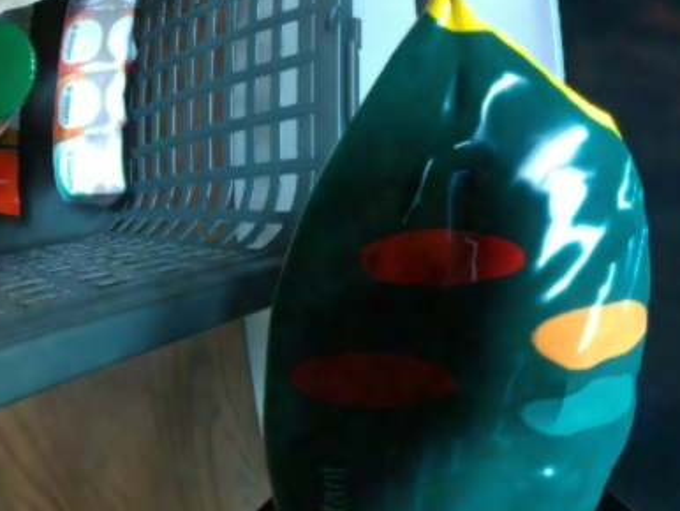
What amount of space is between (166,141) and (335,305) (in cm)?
35.3

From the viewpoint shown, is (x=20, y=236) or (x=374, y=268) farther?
(x=20, y=236)

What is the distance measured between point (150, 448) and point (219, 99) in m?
0.415

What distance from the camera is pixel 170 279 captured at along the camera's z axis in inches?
7.56

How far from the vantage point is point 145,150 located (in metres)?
0.360

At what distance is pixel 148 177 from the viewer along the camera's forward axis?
0.443 meters

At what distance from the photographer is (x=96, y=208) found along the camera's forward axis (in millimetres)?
370

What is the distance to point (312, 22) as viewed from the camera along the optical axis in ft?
0.874

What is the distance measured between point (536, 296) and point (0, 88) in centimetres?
30.1

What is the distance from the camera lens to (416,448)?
4.2 centimetres

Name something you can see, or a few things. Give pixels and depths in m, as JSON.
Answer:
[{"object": "green coffee bag", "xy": [439, 492], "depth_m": 0.042}, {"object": "long multicoloured pack", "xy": [101, 25], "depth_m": 0.298}, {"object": "dark grey plastic basket", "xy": [13, 372], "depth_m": 0.108}]

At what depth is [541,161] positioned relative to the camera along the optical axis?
0.123 ft

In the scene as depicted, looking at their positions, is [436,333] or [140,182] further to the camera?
[140,182]

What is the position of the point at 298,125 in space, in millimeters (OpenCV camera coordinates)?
(-29, -84, 278)

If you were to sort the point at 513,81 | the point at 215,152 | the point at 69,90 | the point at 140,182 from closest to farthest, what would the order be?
the point at 513,81 < the point at 69,90 < the point at 140,182 < the point at 215,152

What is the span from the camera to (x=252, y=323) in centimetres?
55.8

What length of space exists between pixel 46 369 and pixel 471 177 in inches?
5.54

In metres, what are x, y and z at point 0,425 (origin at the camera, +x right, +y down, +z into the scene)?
(-0.316, 0.137, 0.296)
